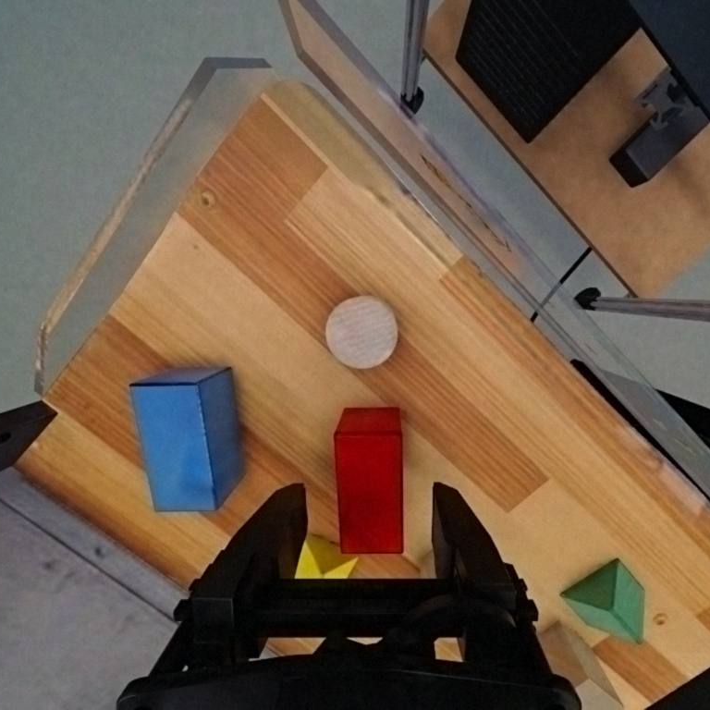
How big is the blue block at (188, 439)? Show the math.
Actual span ≈ 6.6 cm
Edges: (179, 367), (198, 511)
Apparent span = √((198 - 179)² + (511 - 367)²) = 145 px
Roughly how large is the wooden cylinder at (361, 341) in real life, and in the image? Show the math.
Actual span ≈ 2.8 cm
Edges: (361, 295), (361, 368)
Apparent span = 368 - 295 = 73 px
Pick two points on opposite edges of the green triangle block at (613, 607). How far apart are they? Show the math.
Actual span ≈ 3.7 cm
Edges: (591, 626), (640, 584)
Apparent span = √((640 - 591)² + (626 - 584)²) = 65 px
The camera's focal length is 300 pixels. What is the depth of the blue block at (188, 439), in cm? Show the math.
Distance from the camera = focal length × actual span / apparent span = 300 × 6.6 / 145 = 13.7 cm
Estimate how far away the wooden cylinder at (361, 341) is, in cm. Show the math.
Distance from the camera = focal length × actual span / apparent span = 300 × 2.8 / 73 = 11.5 cm
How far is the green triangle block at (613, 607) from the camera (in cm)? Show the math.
Distance from the camera = focal length × actual span / apparent span = 300 × 3.7 / 65 = 17.1 cm
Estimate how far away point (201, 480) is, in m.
0.133
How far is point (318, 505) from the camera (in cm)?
16.8
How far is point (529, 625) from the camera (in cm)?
8.1
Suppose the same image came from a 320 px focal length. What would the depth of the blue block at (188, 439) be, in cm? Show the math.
Distance from the camera = focal length × actual span / apparent span = 320 × 6.6 / 145 = 14.6 cm
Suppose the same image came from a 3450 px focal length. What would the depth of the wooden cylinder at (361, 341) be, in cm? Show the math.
Distance from the camera = focal length × actual span / apparent span = 3450 × 2.8 / 73 = 132.3 cm
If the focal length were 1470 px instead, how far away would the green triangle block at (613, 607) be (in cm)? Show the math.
Distance from the camera = focal length × actual span / apparent span = 1470 × 3.7 / 65 = 83.7 cm
